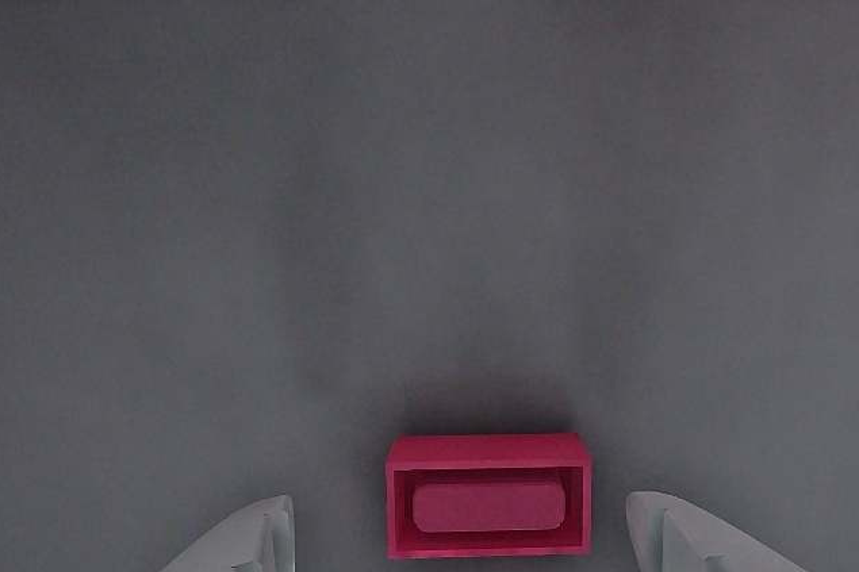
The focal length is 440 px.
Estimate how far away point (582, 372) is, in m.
0.079
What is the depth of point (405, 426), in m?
0.079
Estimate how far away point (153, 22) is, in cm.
7.1
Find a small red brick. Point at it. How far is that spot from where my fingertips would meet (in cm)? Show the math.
Where the fingertips would meet: at (518, 503), depth: about 6.6 cm
Small red brick: at (425, 507), depth: about 6.9 cm
Ahead = object depth - fingertip depth = 6.9 - 6.6 = 0.3 cm
Right of the fingertips: about -1.4 cm
Down from the fingertips: about 0.2 cm
Distance = sqrt(ahead^2 + right^2 + down^2) = sqrt(0.3^2 + (-1.4)^2 + 0.2^2) = 1.4 cm
